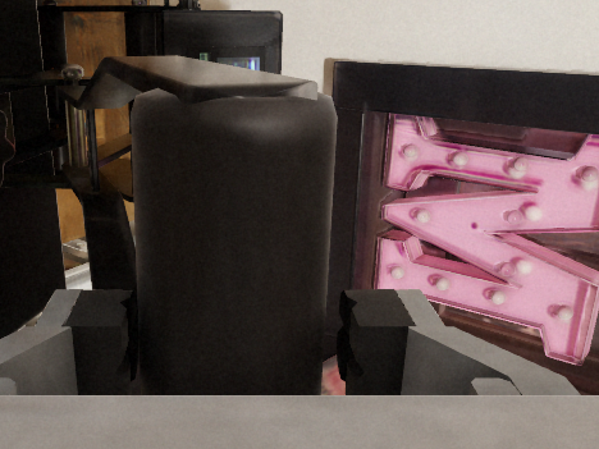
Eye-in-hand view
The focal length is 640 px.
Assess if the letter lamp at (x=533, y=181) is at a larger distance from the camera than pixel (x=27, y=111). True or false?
True.

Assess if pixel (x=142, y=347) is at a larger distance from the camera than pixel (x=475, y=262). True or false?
False.

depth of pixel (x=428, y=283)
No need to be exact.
73 centimetres.

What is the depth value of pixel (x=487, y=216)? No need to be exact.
67 centimetres.

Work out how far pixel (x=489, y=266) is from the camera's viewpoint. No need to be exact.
69 centimetres.

